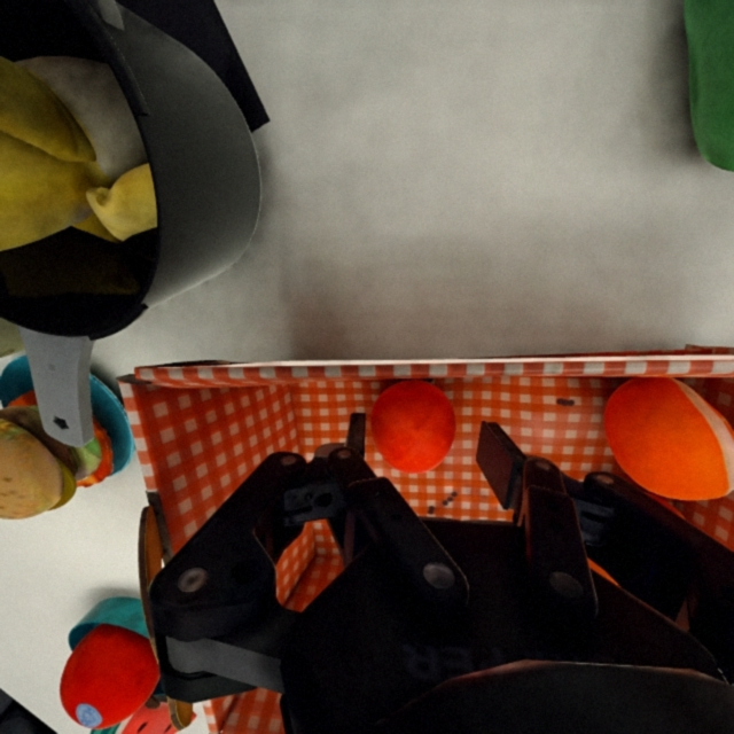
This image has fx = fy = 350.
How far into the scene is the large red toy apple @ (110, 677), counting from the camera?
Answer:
28.4 centimeters from the camera.
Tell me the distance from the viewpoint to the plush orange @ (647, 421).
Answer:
Somewhere near 14.1 centimeters.
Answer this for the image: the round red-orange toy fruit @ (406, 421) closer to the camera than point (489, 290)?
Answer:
yes
